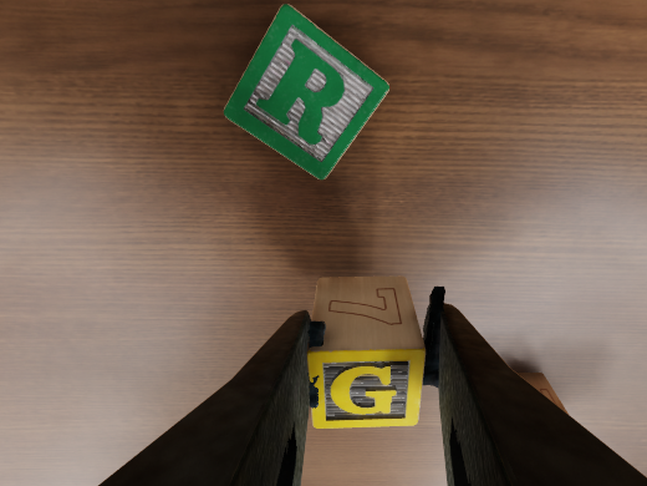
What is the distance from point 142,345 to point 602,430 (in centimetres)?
23.1

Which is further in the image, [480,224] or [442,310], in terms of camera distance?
[480,224]

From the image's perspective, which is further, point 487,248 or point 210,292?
point 210,292

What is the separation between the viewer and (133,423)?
187mm

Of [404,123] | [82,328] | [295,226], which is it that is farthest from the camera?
[82,328]

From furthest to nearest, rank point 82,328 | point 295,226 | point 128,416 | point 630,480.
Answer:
point 128,416 > point 82,328 > point 295,226 > point 630,480

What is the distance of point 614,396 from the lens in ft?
0.498

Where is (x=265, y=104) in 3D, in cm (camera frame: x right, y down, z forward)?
(-1.3, -3.4, 7.3)

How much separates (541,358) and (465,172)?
0.100 m

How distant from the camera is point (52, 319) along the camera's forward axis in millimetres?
157

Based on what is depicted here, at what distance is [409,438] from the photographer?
0.583 ft

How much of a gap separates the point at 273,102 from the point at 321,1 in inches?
1.61

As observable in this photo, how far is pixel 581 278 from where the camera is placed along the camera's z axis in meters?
0.121

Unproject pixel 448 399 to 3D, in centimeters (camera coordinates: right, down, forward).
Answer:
(2.8, 3.2, 7.1)

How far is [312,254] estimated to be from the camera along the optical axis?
12.8 cm

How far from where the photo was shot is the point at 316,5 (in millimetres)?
85

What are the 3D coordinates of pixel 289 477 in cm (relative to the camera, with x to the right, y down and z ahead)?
(-0.6, 4.6, 7.4)

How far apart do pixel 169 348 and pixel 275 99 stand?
129 millimetres

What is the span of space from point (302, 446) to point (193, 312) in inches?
3.32

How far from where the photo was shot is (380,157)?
0.346 feet

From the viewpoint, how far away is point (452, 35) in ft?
0.275

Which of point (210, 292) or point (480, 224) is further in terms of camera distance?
point (210, 292)

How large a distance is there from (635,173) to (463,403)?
0.110m
